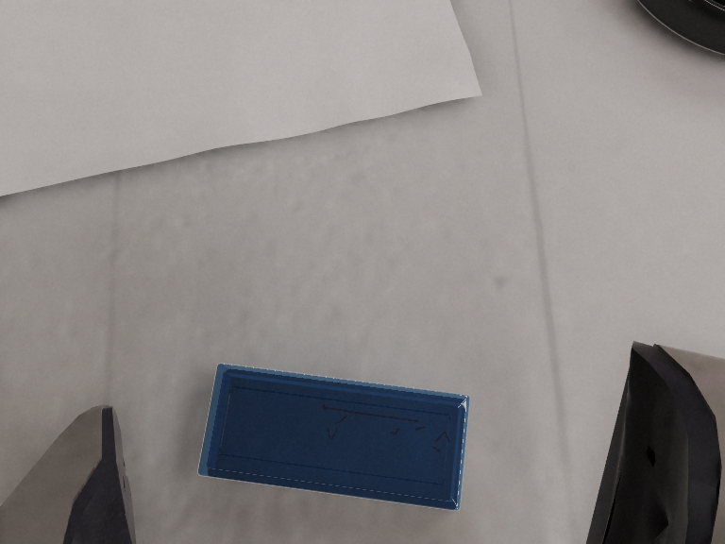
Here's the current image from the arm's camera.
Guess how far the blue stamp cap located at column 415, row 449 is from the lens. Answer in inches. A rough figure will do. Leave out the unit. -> 5
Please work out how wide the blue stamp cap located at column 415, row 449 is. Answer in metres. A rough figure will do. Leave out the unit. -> 0.02
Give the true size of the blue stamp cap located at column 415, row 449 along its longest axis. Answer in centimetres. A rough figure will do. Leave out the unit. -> 5
